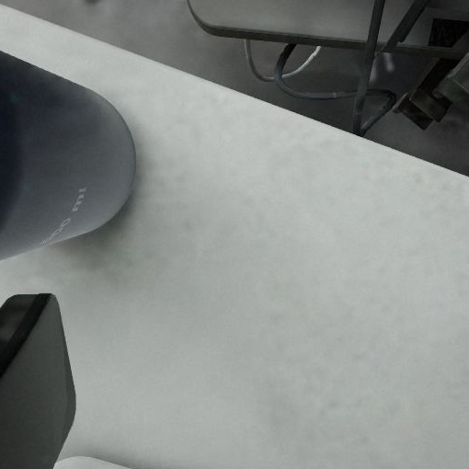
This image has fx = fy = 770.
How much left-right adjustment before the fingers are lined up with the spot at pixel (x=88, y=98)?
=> Left 80 mm
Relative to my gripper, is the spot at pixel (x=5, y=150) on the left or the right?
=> Left
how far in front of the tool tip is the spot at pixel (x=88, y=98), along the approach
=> 200 mm
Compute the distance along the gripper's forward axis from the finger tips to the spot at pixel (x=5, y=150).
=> 81 mm
